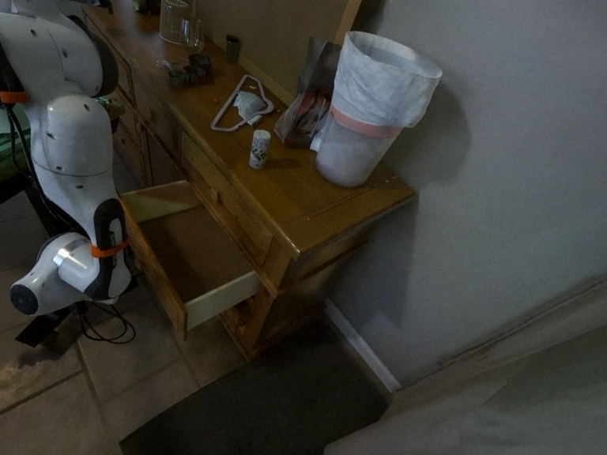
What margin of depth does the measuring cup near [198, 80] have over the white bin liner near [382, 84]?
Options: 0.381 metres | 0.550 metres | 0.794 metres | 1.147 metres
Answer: 0.381 metres
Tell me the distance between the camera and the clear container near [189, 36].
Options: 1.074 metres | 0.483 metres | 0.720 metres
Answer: 1.074 metres
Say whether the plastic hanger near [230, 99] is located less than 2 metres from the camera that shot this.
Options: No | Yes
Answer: Yes
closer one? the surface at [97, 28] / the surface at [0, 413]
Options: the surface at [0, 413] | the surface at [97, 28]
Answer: the surface at [0, 413]
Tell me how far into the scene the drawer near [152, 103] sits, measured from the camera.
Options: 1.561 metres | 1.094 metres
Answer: 1.094 metres
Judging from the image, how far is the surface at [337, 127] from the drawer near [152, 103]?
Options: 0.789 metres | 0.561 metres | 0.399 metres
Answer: 0.789 metres
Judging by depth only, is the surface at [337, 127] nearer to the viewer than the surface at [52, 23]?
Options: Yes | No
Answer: No
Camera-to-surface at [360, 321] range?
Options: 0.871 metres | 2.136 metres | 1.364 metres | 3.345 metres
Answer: 1.364 metres
